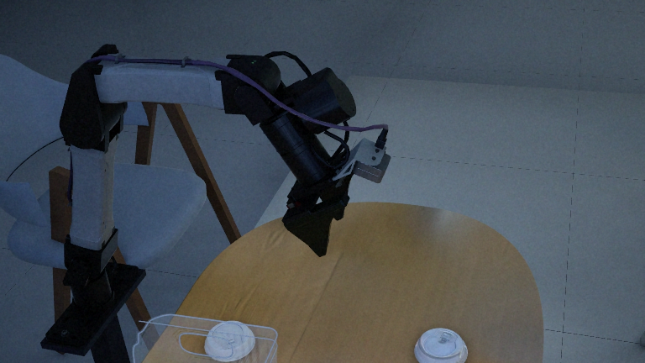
Q1. checking depth order, the point at (2, 213) or the point at (28, 92) nearer the camera? Format: JSON
A1. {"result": "point at (28, 92)"}

Q2. Can you tell how far the point at (490, 210) is from the camera? Measure in m. Format: JSON
A2. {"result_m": 2.52}

Q3. Ranking the point at (296, 247) and the point at (512, 234) by distance from the camera, which comes out farther? Format: JSON
A3. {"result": "point at (512, 234)"}

Q4. How far back from the lens is the point at (430, 243)? Measure in m. Format: JSON
A4. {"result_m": 1.43}

